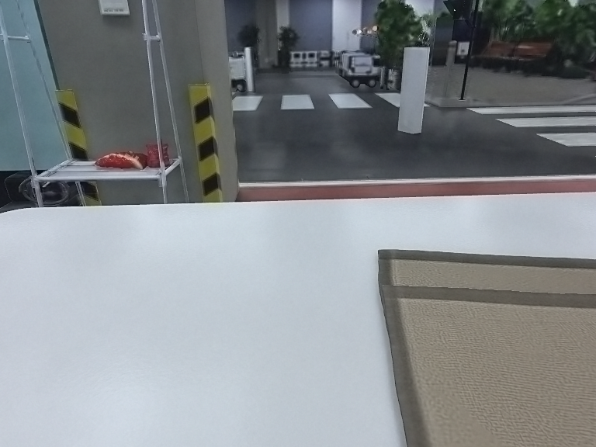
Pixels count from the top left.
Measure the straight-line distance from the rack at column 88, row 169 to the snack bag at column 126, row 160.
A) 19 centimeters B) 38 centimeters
A) 19 centimeters
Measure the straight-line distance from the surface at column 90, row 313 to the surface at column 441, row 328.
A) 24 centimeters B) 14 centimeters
A) 24 centimeters
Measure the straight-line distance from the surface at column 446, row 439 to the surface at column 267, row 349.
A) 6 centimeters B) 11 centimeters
B) 11 centimeters
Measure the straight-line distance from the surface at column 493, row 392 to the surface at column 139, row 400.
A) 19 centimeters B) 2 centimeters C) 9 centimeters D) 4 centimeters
A) 19 centimeters
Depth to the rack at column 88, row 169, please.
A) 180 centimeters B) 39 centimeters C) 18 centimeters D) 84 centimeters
A) 180 centimeters
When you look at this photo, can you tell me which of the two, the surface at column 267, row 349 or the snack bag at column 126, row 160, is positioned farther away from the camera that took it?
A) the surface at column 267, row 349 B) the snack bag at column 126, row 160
B) the snack bag at column 126, row 160
